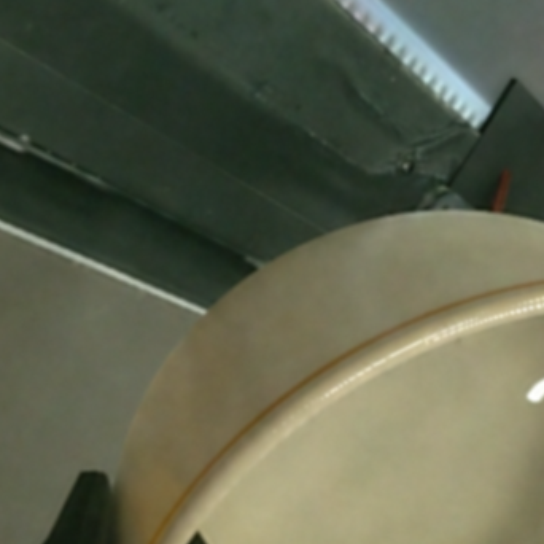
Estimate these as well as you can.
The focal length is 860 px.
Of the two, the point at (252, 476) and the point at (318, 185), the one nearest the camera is the point at (252, 476).
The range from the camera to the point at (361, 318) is 13.5 centimetres.
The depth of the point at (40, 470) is 38.5 centimetres.
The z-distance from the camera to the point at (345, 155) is 41.3 centimetres.
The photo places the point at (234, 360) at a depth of 14.6 centimetres.
